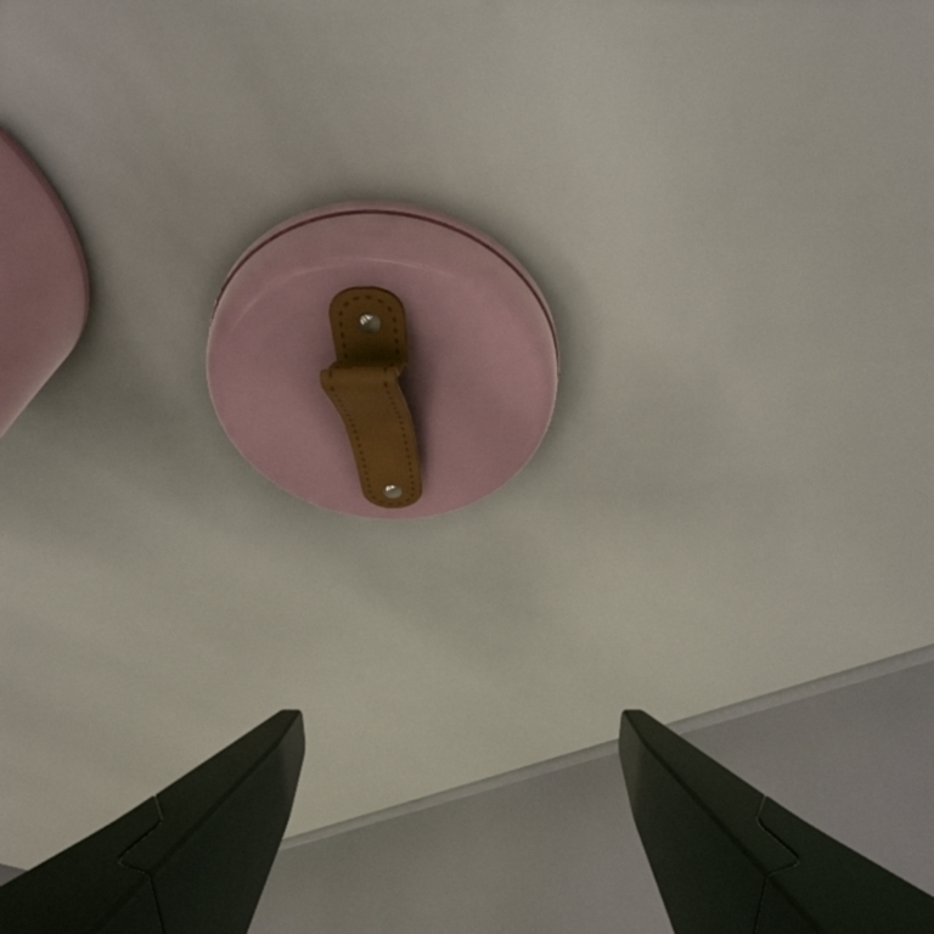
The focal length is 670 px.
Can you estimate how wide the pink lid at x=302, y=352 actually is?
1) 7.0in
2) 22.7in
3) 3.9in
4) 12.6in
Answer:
3
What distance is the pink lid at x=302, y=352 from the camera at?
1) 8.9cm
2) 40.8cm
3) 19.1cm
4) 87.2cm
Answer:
3
